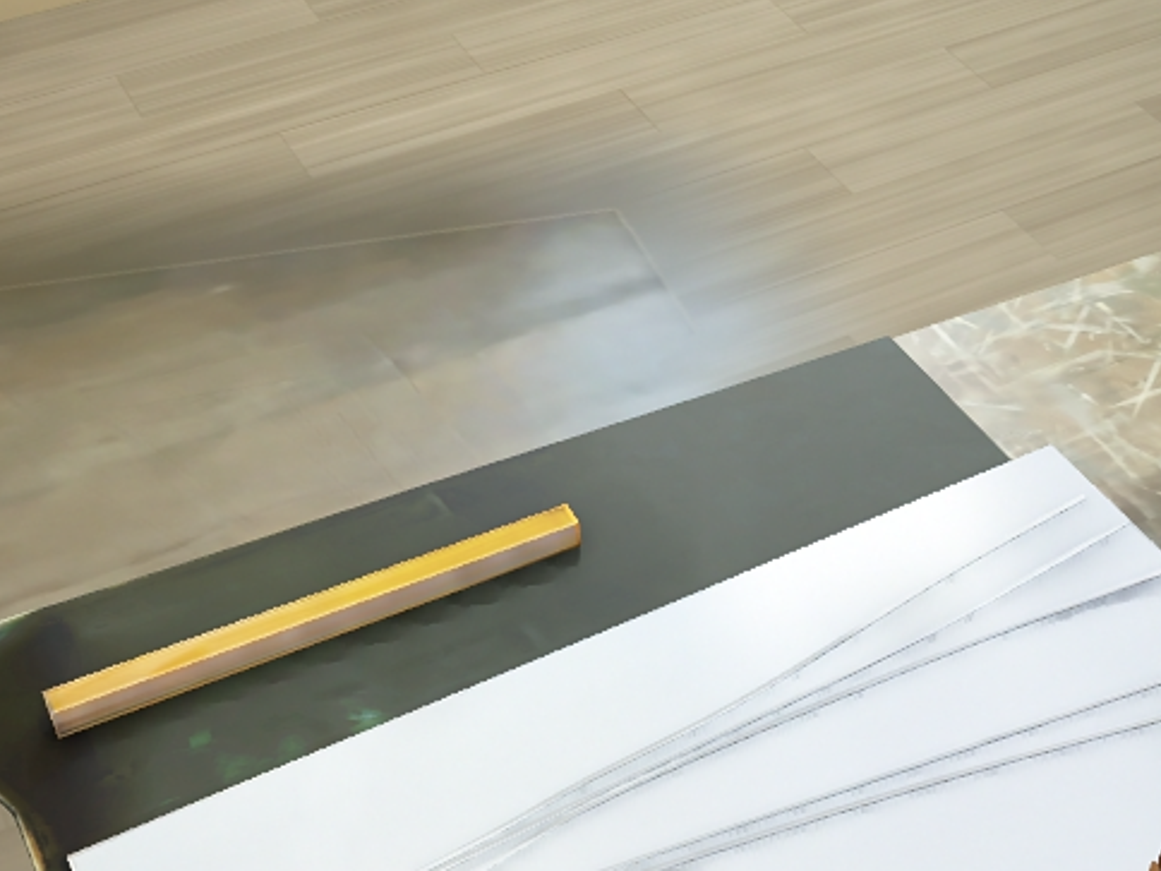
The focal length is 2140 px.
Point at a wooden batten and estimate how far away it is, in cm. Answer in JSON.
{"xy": [140, 677], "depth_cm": 156.6}
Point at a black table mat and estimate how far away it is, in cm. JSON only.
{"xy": [811, 447], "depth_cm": 179.9}
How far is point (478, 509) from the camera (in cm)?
174.1
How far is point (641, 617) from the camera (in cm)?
164.3
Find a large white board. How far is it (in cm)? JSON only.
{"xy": [713, 656], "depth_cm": 161.2}
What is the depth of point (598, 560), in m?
1.696
